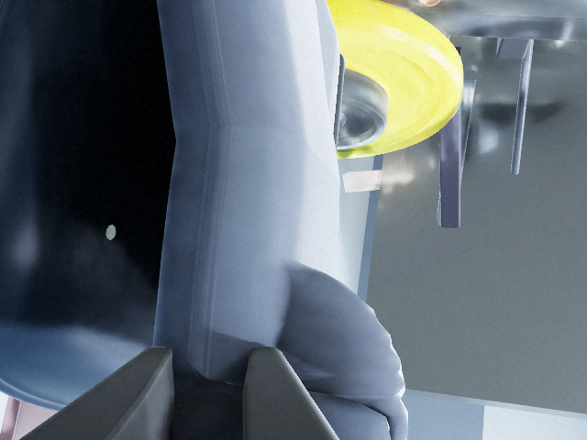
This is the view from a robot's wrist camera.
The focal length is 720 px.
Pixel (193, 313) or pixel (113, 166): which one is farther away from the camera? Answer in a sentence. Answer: Comparing how far pixel (193, 313) and pixel (113, 166) are from the camera, the farther is pixel (113, 166).
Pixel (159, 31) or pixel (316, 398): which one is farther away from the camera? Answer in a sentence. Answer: Comparing how far pixel (159, 31) and pixel (316, 398) are from the camera, the farther is pixel (159, 31).
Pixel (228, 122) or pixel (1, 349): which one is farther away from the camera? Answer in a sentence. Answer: Comparing how far pixel (228, 122) and pixel (1, 349) are from the camera, the farther is pixel (1, 349).
